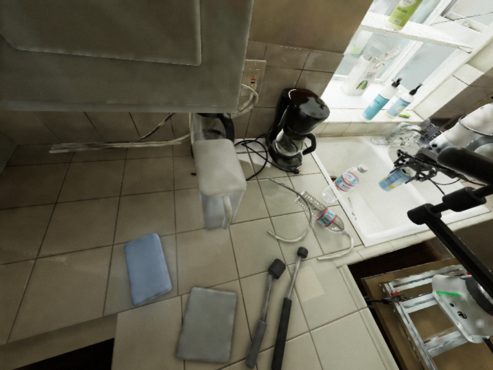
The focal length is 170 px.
The maximum extent of the filter jug is roughly 21.7 centimeters.
The z-distance from the camera to the grey rectangular slab @ column 208, row 325 is 39.6 centimeters.
To fit around the grey rectangular slab @ column 208, row 325, the fingers should spread 11.7 centimeters.
